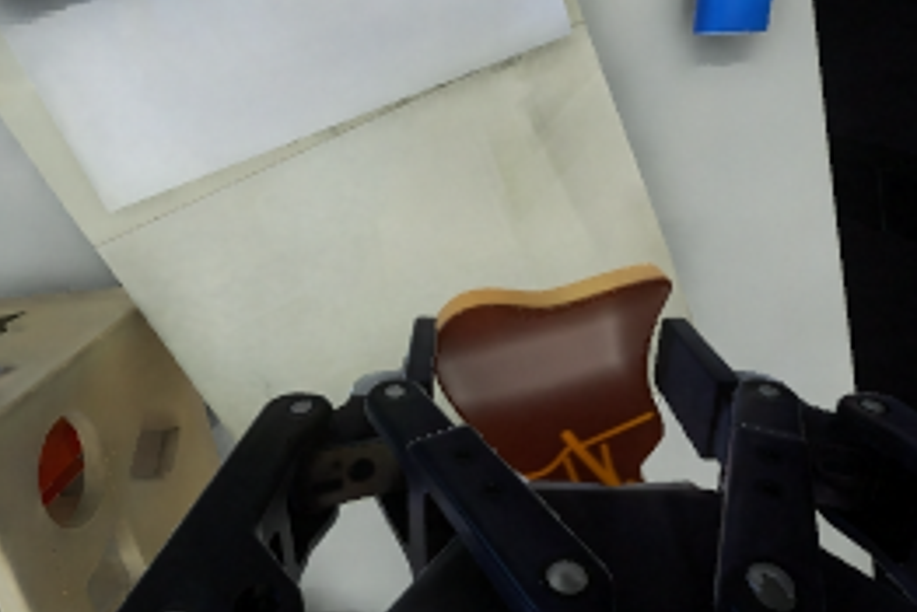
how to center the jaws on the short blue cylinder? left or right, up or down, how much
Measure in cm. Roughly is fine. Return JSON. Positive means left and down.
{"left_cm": -9, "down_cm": -10}

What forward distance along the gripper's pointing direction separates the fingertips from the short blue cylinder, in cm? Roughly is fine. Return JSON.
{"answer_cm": 11}

